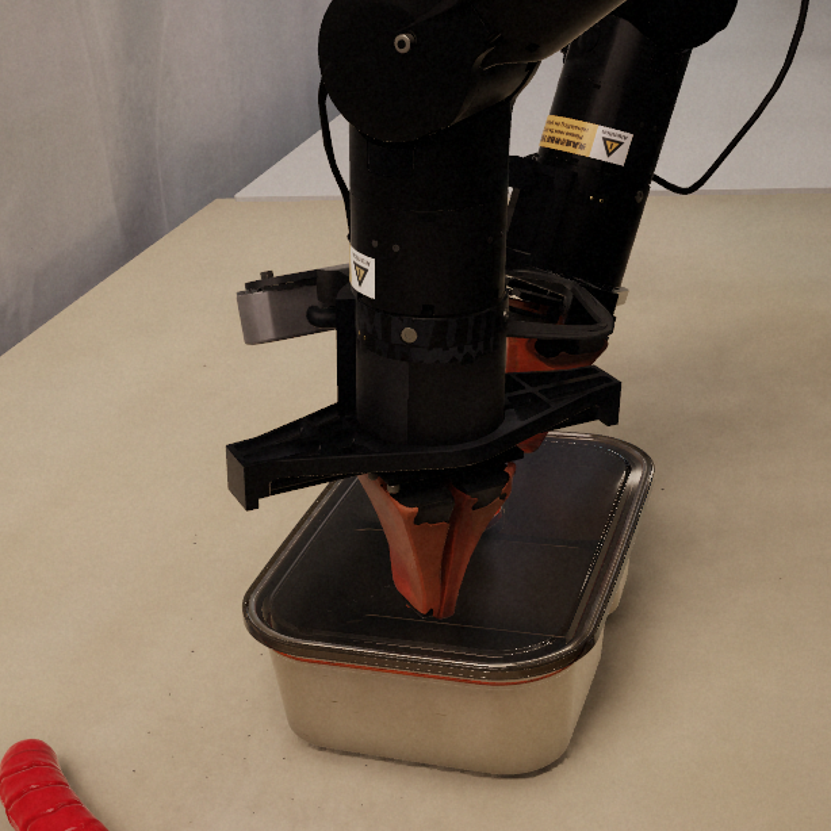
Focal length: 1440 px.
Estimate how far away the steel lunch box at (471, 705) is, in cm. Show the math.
True size ≈ 12.9 cm
Edges: (287, 717), (585, 699)
Size in pixels = sqrt((585 - 287)^2 + (717 - 699)^2) = 299 px
Distance from the camera = focal length * true size / size in pixels = 1440 * 12.9 / 299 = 62.1 cm
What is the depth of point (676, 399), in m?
0.93
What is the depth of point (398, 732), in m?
0.61
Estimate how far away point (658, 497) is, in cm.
81.5
